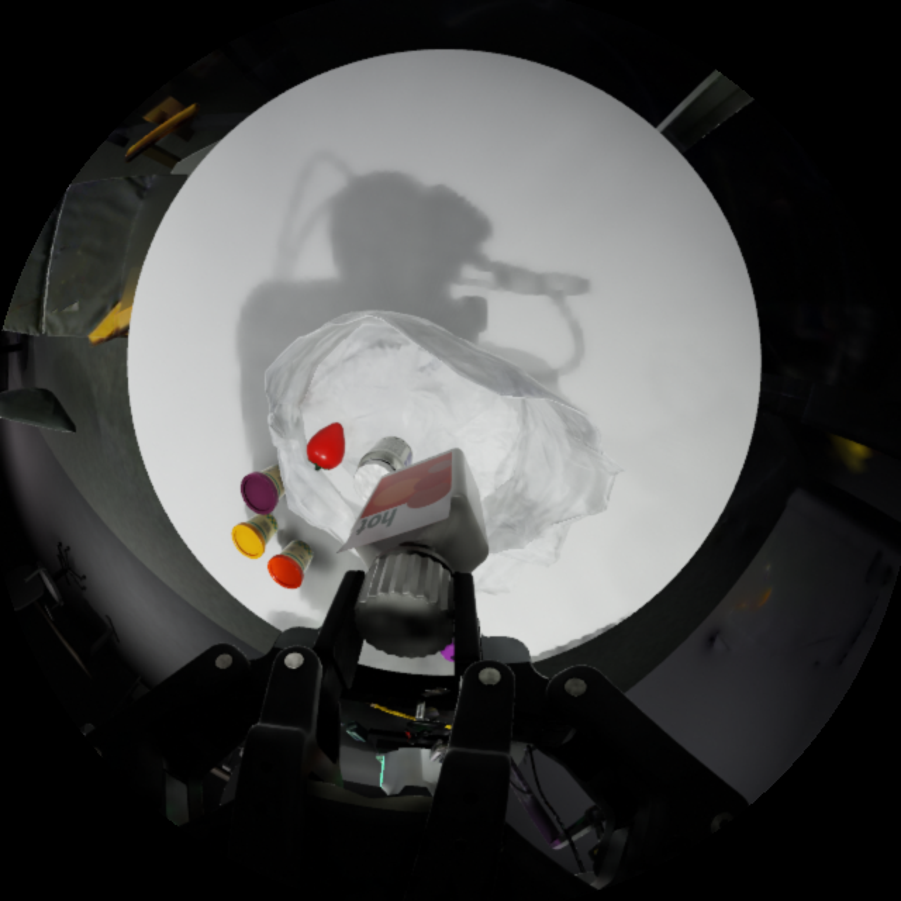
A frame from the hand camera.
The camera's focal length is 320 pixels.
the red toy strawberry near (324, 441) lateral position vs fingertips (mm; count right as positive) = -115
the rectangular bottle near (449, 520) lateral position vs fingertips (mm; count right as positive) = +14
Wrist image vertical direction from the gripper's centerline for the rectangular bottle near (449, 520) = up
camera range to the rectangular bottle near (449, 520) (mm) = 116
forward distance from fingertips along the gripper's pointing direction to the red toy strawberry near (324, 441) (mm) = 215
